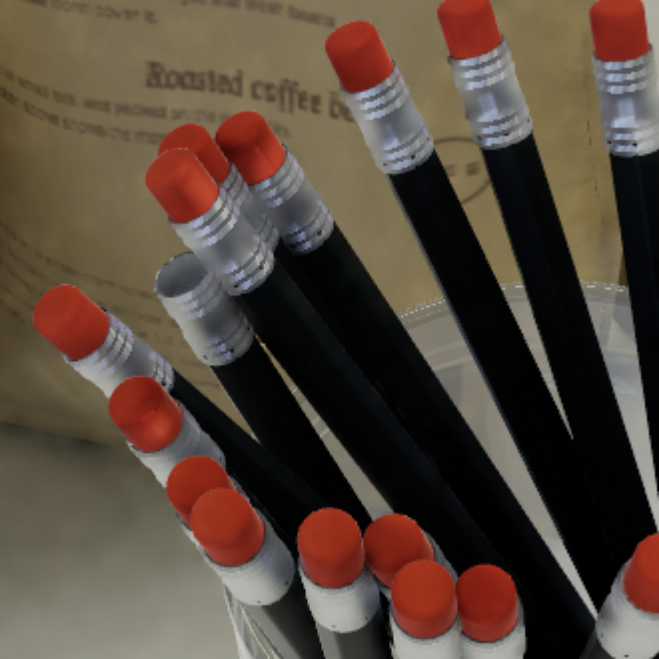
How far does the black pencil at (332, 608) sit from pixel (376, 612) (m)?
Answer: 0.011 m
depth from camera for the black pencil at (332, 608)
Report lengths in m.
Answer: 0.397 m
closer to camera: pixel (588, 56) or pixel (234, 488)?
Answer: pixel (234, 488)
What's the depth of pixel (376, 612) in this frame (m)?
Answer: 0.406 m
